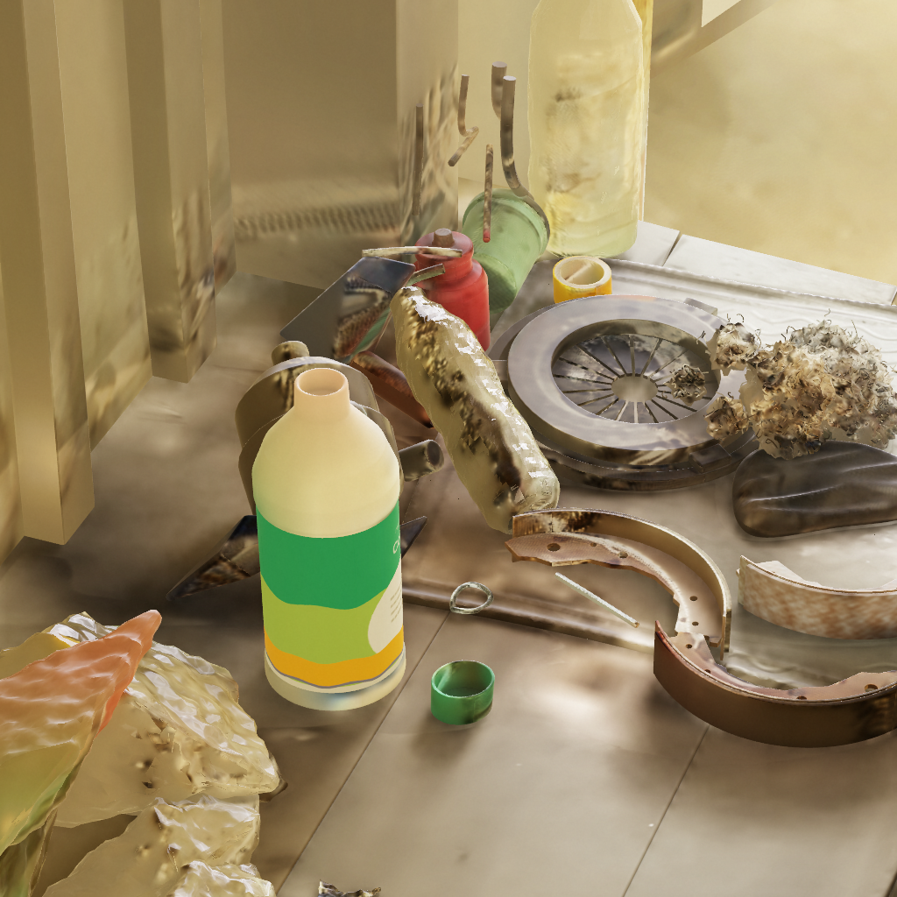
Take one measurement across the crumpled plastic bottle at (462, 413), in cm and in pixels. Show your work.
Physical span ≈ 5.8 cm
Opposite edges: (436, 429), (503, 391)
Apparent span = √((503 - 436)² + (429 - 391)²) = 77 px
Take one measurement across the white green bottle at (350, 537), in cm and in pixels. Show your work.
Physical span ≈ 9.5 cm
Opposite edges: (258, 541), (400, 536)
Apparent span = √((400 - 258)² + (541 - 536)²) = 142 px
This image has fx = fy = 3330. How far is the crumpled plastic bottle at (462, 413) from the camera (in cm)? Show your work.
Depth = focal length × physical span / apparent span = 3330 × 5.8 / 77 = 250.8 cm
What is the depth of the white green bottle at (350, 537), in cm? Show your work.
Depth = focal length × physical span / apparent span = 3330 × 9.5 / 142 = 222.8 cm
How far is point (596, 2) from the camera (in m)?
2.62
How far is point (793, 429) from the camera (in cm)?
248.0
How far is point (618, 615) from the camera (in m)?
2.33
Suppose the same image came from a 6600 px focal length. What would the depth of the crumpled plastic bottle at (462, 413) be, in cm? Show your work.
Depth = focal length × physical span / apparent span = 6600 × 5.8 / 77 = 497.1 cm
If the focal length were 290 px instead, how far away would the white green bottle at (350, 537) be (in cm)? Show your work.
Depth = focal length × physical span / apparent span = 290 × 9.5 / 142 = 19.4 cm
